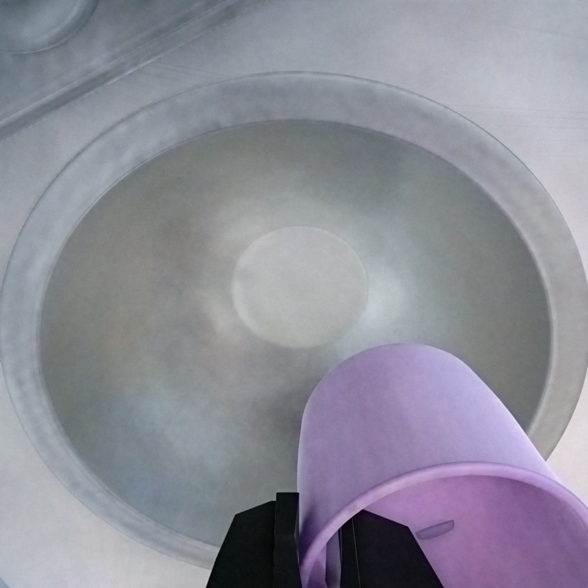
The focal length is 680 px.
Say the depth of the spot at pixel 106,173.
Somewhere near 0.162 m.
please estimate depth for the spot at pixel 166,377
About 0.236 m from the camera.
What's the distance to the spot at pixel 579,417 from the camera position?
Depth: 0.196 m.
Checking: how far is the spot at pixel 53,332 from the spot at pixel 277,263?
I'd say 0.080 m.
Depth estimate for the spot at pixel 53,332, please.
Depth: 0.190 m.
Farther one, the spot at pixel 506,210 or the spot at pixel 303,404?
The spot at pixel 303,404 is further.
